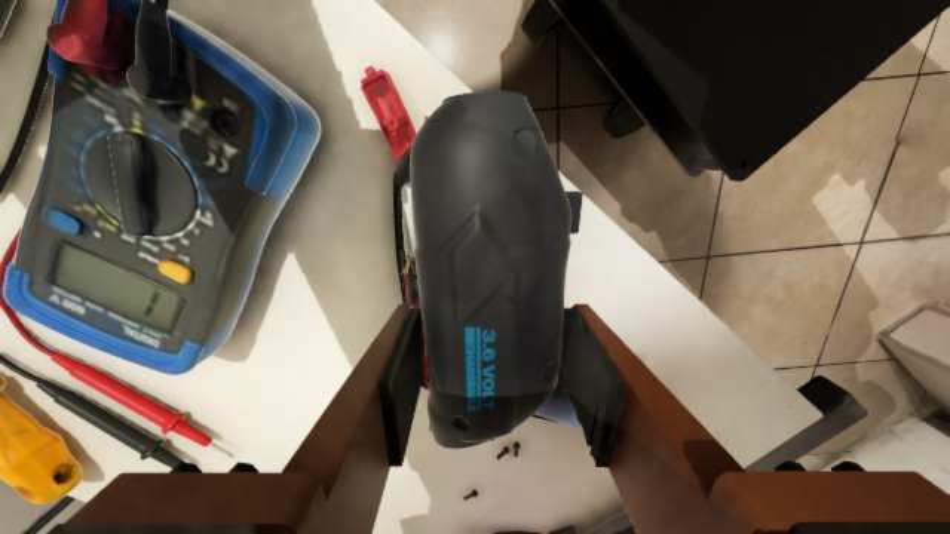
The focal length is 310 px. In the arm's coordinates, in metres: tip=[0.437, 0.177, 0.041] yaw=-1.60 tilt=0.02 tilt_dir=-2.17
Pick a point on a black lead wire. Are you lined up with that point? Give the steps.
Black lead wire: pixel (40, 85)
Where the gripper would land: (484, 276)
Error right in the image ≈ -0.187 m
Error up in the image ≈ 0.085 m
Image right, in the arm's axes = (cos(yaw), sin(yaw)) = (cos(-1.60), sin(-1.60)) = (-0.029, -1.000)
Image up, in the arm's axes = (-sin(yaw), cos(yaw)) = (1.000, -0.029)
Move = error right × image right + error up × image up = -0.187 × (-0.029, -1.000) + 0.085 × (1.000, -0.029) = (0.090, 0.185) m
Goal = tip + move = (0.437, 0.177) + (0.090, 0.185) = (0.527, 0.362) m
Distance to move = √(0.090² + 0.185²) = 0.206 m
Lined up (within 0.02 m)? 0.206 ≥ 0.02, so no
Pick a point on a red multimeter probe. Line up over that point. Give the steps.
Red multimeter probe: pixel (168, 422)
Where the gripper would land: (484, 276)
Error right in the image ≈ -0.188 m
Error up in the image ≈ -0.094 m
Image right, in the arm's axes = (cos(yaw), sin(yaw)) = (cos(-1.60), sin(-1.60)) = (-0.029, -1.000)
Image up, in the arm's axes = (-sin(yaw), cos(yaw)) = (1.000, -0.029)
Move = error right × image right + error up × image up = -0.188 × (-0.029, -1.000) + (-0.094) × (1.000, -0.029) = (-0.089, 0.191) m
Goal = tip + move = (0.437, 0.177) + (-0.089, 0.191) = (0.348, 0.368) m
Distance to move = √((-0.089)² + 0.191²) = 0.211 m
Already lined up (within 0.02 m)? 0.211 ≥ 0.02, so no
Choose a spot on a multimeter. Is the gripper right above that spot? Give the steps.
Multimeter: pixel (186, 198)
Where the gripper would land: (484, 276)
Error right in the image ≈ -0.114 m
Error up in the image ≈ 0.043 m
Image right, in the arm's axes = (cos(yaw), sin(yaw)) = (cos(-1.60), sin(-1.60)) = (-0.029, -1.000)
Image up, in the arm's axes = (-sin(yaw), cos(yaw)) = (1.000, -0.029)
Move = error right × image right + error up × image up = -0.114 × (-0.029, -1.000) + 0.043 × (1.000, -0.029) = (0.046, 0.113) m
Goal = tip + move = (0.437, 0.177) + (0.046, 0.113) = (0.483, 0.290) m
Distance to move = √(0.046² + 0.113²) = 0.122 m
Lined up (within 0.02 m)? 0.122 ≥ 0.02, so no
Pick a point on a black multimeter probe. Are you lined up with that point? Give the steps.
Black multimeter probe: pixel (95, 414)
Where the gripper would land: (484, 276)
Error right in the image ≈ -0.233 m
Error up in the image ≈ -0.090 m
Image right, in the arm's axes = (cos(yaw), sin(yaw)) = (cos(-1.60), sin(-1.60)) = (-0.029, -1.000)
Image up, in the arm's axes = (-sin(yaw), cos(yaw)) = (1.000, -0.029)
Move = error right × image right + error up × image up = -0.233 × (-0.029, -1.000) + (-0.090) × (1.000, -0.029) = (-0.083, 0.236) m
Goal = tip + move = (0.437, 0.177) + (-0.083, 0.236) = (0.354, 0.413) m
Distance to move = √((-0.083)² + 0.236²) = 0.250 m
Lined up (within 0.02 m)? 0.250 ≥ 0.02, so no
